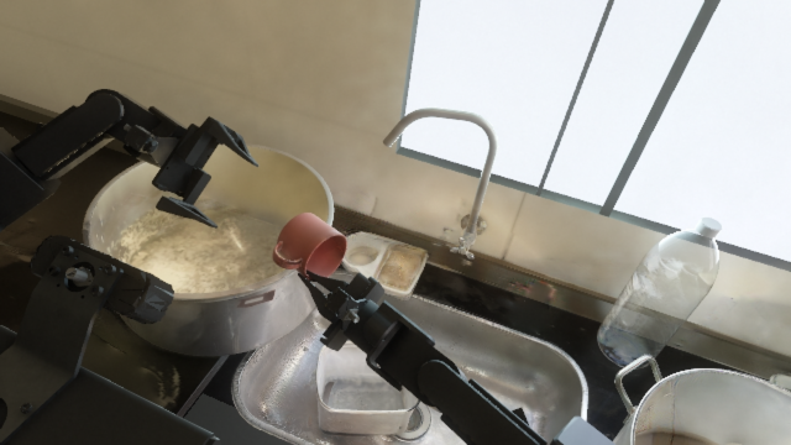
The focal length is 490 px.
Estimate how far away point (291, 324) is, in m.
0.844
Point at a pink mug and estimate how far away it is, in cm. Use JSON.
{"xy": [302, 250], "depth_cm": 64.6}
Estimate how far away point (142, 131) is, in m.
0.611
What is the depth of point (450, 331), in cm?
101.3
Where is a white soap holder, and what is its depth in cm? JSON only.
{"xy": [356, 260], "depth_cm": 105.1}
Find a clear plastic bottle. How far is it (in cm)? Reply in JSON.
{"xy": [647, 296], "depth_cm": 80.7}
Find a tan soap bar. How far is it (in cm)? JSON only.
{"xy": [401, 262], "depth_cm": 103.3}
